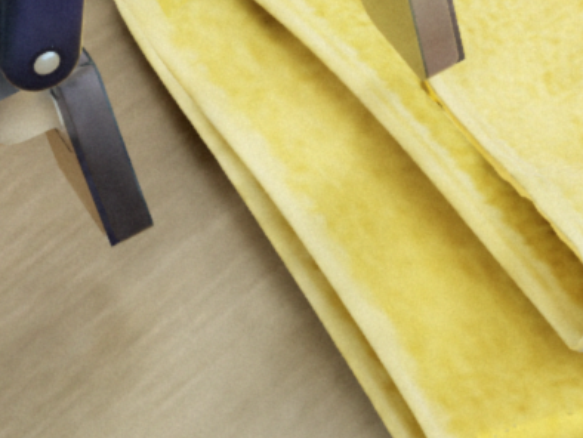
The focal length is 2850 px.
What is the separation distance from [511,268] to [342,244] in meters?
0.03

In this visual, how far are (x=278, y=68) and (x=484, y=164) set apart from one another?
0.05 metres

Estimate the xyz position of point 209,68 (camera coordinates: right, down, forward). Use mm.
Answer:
(-14, -25, 478)

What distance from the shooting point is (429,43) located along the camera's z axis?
17.27 inches

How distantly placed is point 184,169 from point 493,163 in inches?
2.25

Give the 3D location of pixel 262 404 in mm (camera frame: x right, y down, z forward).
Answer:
(-4, 28, 433)

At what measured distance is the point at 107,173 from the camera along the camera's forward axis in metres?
0.42

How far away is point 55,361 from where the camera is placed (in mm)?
440

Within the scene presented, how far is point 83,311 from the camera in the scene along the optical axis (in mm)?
448

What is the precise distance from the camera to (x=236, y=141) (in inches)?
18.12

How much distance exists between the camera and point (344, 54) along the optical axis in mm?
467

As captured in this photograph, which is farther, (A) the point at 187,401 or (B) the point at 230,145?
(B) the point at 230,145

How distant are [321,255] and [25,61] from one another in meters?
0.06

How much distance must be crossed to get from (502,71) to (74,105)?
0.09 meters

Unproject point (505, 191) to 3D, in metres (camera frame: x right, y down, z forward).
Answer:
(0.033, -0.004, 0.436)

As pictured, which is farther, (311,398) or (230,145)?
(230,145)

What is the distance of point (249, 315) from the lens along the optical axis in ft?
1.46

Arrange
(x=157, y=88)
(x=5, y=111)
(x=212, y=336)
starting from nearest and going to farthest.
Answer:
(x=5, y=111) < (x=212, y=336) < (x=157, y=88)

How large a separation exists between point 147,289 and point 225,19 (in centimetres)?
5.8

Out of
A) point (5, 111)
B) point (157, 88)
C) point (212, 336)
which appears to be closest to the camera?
point (5, 111)

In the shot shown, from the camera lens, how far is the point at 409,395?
0.42 meters

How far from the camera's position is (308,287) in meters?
0.44
